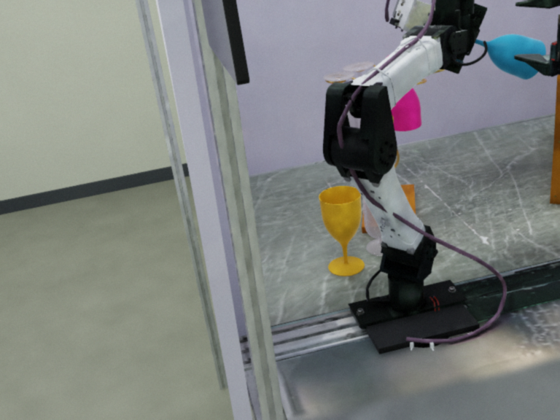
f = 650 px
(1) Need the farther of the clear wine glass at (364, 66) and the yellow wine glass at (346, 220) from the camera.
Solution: the clear wine glass
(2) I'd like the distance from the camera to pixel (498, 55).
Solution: ~1.29 m
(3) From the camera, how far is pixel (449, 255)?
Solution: ~1.33 m
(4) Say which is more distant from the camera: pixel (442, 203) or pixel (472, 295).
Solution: pixel (442, 203)
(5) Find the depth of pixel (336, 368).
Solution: ~1.06 m
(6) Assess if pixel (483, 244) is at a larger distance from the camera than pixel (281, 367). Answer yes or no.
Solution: yes
